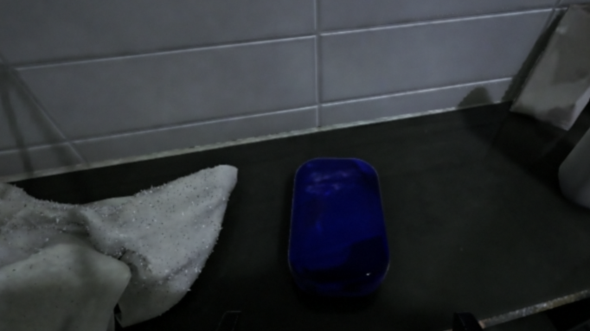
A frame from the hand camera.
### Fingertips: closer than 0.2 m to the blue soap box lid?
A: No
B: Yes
B

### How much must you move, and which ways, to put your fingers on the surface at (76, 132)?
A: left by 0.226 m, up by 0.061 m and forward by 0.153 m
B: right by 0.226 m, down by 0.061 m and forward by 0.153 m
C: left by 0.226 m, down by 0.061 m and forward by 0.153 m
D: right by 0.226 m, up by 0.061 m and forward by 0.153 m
A

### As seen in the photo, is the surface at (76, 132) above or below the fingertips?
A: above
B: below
A

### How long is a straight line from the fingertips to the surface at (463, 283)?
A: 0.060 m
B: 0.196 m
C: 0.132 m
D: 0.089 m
C

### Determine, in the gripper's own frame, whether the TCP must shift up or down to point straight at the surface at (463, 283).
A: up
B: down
B

